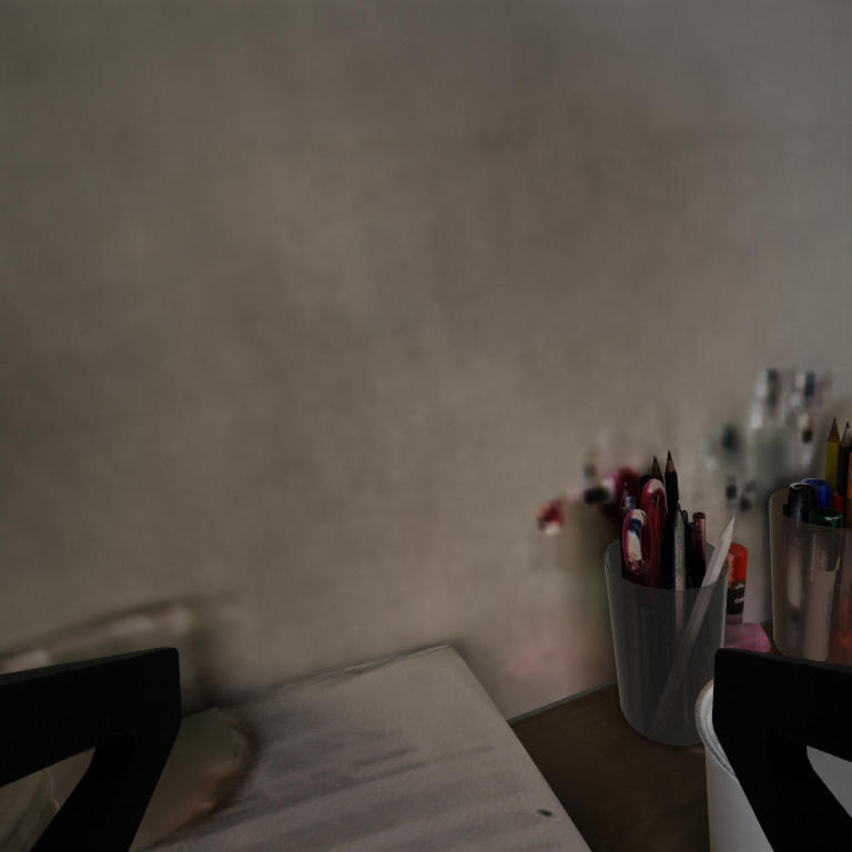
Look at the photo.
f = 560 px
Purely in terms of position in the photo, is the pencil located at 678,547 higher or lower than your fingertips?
In the photo, the pencil located at 678,547 appears higher than the fingertips.
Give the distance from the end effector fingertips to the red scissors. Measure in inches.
11.0 inches.
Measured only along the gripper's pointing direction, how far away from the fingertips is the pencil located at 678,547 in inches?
10.0 inches along the approach axis.
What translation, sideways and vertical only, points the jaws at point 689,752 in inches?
Move 6.4 inches right and 7.2 inches down.
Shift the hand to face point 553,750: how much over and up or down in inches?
Just 3.1 inches right and 7.6 inches down.
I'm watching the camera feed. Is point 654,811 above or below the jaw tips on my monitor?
In the image, point 654,811 is below the jaw tips.
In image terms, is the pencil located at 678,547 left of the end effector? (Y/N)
N
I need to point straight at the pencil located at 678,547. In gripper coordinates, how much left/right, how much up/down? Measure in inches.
Move the gripper 6.1 inches right and 2.2 inches down.
